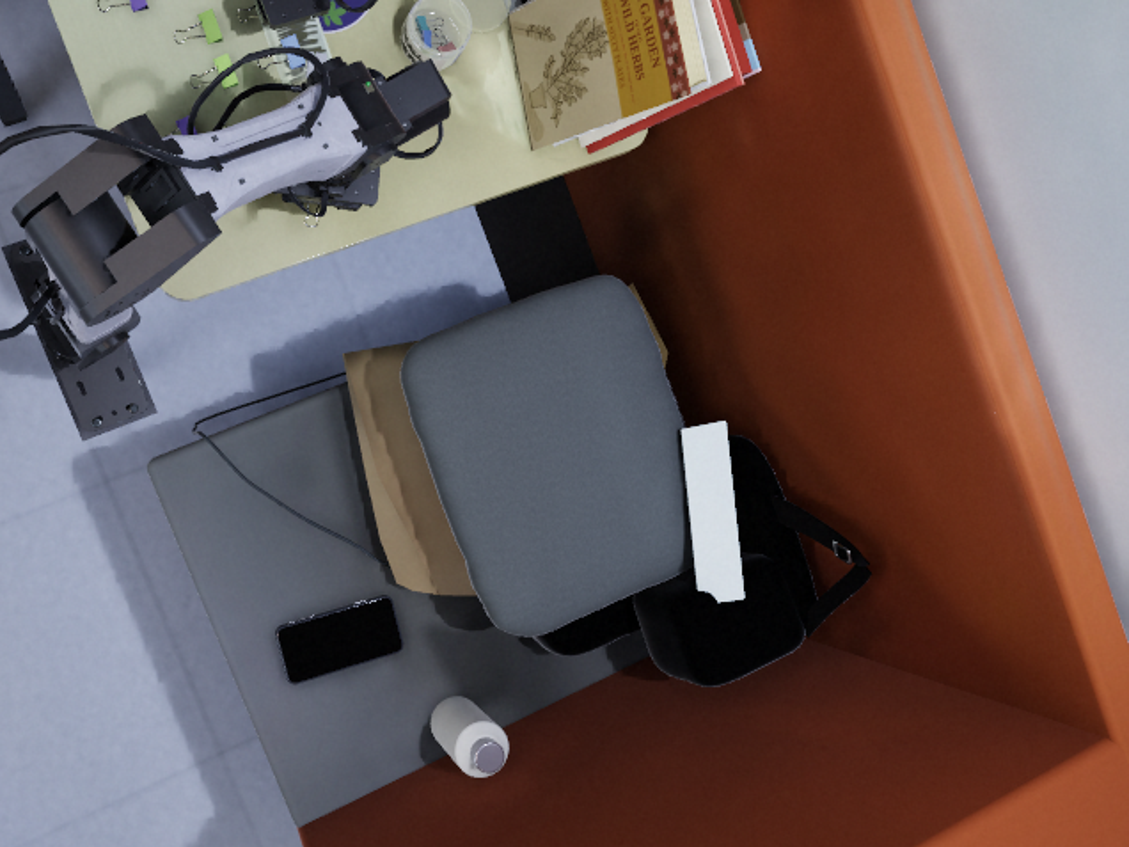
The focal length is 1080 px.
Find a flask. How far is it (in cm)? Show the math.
Pixel: (469, 737)
Edge pixels: (449, 756), (488, 717)
Size in the image = sqrt((488 - 449)^2 + (756 - 717)^2) = 55 px
Physical size ≈ 7.0 cm
Distance from the camera = focal length * physical size / size in the image = 1080 * 7.0 / 55 = 137.5 cm
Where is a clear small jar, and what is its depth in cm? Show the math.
Pixel: (451, 23)
Edge pixels: (401, 35), (470, 35)
Size in the image = 470 - 401 = 69 px
Physical size ≈ 7.8 cm
Distance from the camera = focal length * physical size / size in the image = 1080 * 7.8 / 69 = 122.1 cm
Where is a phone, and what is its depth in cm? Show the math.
Pixel: (363, 627)
Edge pixels: (280, 656), (397, 622)
Size in the image = sqrt((397 - 280)^2 + (656 - 622)^2) = 122 px
Physical size ≈ 16.3 cm
Distance from the camera = focal length * physical size / size in the image = 1080 * 16.3 / 122 = 144.3 cm
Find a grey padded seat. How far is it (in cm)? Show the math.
Pixel: (522, 446)
Edge pixels: (506, 305), (614, 601)
Size in the image = sqrt((614 - 506)^2 + (601 - 305)^2) = 315 px
Physical size ≈ 38.8 cm
Distance from the camera = focal length * physical size / size in the image = 1080 * 38.8 / 315 = 133.0 cm
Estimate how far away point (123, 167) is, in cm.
69.7
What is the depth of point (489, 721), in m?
1.39
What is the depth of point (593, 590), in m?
1.33
